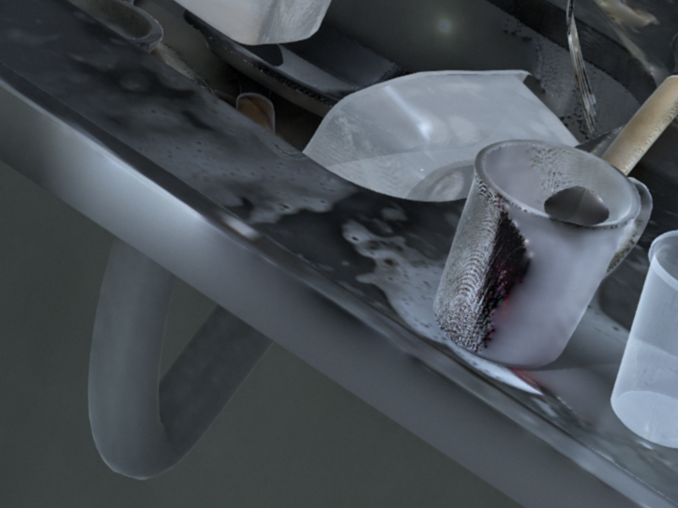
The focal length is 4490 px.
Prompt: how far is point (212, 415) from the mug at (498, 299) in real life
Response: about 0.60 m

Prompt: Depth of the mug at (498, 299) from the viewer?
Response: about 2.29 m

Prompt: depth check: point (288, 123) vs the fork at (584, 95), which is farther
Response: point (288, 123)

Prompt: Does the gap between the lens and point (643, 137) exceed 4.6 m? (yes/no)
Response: no

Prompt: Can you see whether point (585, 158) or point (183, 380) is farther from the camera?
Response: point (183, 380)

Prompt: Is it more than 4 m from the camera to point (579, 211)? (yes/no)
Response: no

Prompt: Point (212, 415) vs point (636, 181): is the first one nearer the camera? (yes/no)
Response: no

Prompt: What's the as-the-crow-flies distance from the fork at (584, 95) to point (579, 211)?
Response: about 0.07 m

